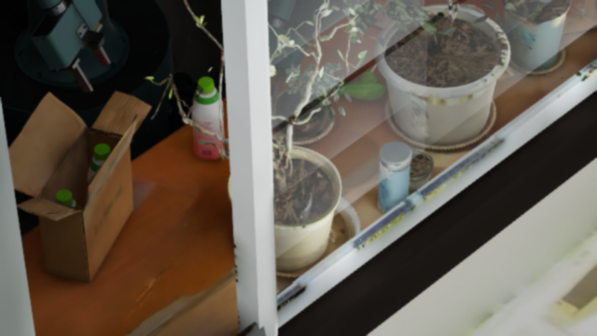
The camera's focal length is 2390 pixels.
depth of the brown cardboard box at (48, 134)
About 444 cm.
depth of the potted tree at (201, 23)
About 431 cm.
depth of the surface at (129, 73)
About 516 cm.
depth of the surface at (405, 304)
About 464 cm.
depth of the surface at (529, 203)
About 480 cm.
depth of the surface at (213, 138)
About 467 cm.
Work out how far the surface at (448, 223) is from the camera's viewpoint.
About 462 cm.
